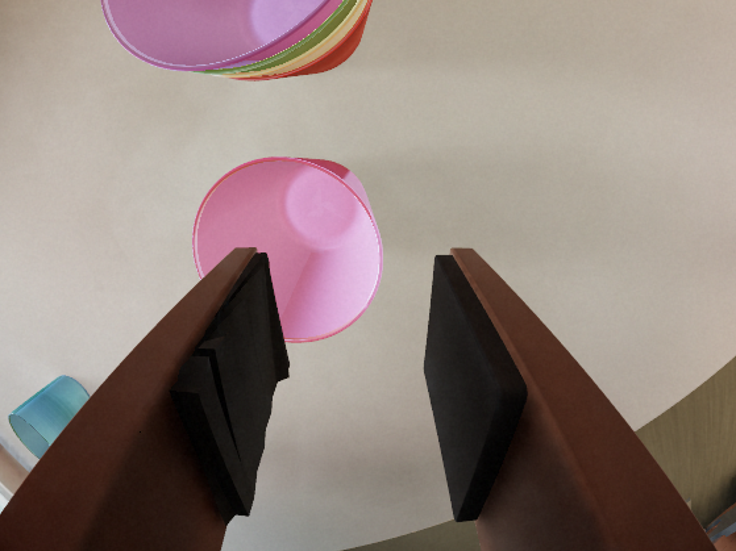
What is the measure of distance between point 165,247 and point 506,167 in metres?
0.225

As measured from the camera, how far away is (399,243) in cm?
22.0

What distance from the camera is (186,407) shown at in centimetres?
3.2

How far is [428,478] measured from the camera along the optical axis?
0.311 metres

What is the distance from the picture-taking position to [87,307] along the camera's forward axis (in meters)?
0.259

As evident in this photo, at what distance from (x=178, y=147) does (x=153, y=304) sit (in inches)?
4.78

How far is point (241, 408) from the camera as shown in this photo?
4.5 cm

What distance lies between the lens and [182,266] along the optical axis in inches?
9.27

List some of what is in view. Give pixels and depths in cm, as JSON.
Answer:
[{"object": "pale yellow plastic cup", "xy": [304, 57], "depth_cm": 9.4}, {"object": "green plastic cup", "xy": [349, 0], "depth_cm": 7.6}]

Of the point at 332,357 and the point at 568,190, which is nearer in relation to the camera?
the point at 568,190

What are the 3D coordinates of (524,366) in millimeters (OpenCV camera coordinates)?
(15, 9, 34)

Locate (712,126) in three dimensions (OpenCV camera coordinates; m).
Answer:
(0.240, -0.104, 0.165)

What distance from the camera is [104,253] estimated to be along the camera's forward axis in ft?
0.773

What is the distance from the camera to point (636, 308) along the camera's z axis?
0.741 feet

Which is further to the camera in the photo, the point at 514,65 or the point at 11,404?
the point at 11,404

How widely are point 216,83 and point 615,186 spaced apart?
0.249 meters

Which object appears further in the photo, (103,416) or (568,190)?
(568,190)

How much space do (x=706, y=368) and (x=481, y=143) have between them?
314mm
